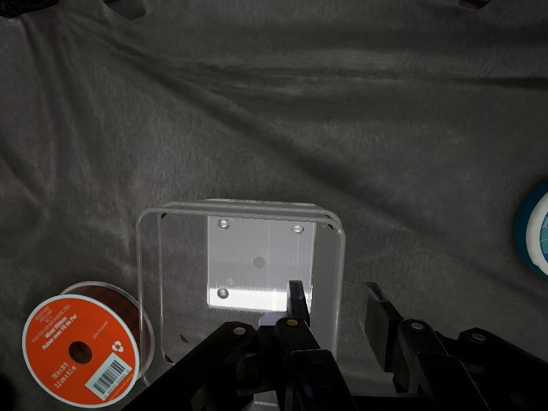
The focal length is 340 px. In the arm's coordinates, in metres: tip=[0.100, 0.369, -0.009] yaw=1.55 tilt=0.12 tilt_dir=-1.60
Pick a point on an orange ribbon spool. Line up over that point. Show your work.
Orange ribbon spool: at (76, 369)
Spot straight below the gripper: (330, 293)
Gap right in the picture: about -0.192 m
Gap up in the picture: about -0.110 m
Picture right, in the arm's axes = (cos(yaw), sin(yaw)) = (cos(1.55), sin(1.55)) = (0.021, 1.000)
Picture up, in the arm's axes = (-sin(yaw), cos(yaw)) = (-1.000, 0.021)
Move = gap right * picture right + gap up * picture up = -0.192 * (0.021, 1.000) + (-0.110) * (-1.000, 0.021) = (0.106, -0.194) m
New position = tip + move = (0.100, 0.369) + (0.106, -0.194) = (0.206, 0.175) m
Distance to move = sqrt(0.106^2 + (-0.194)^2) = 0.221 m
Lined up before the move (within 0.02 m)? 0.221 >= 0.02, so no
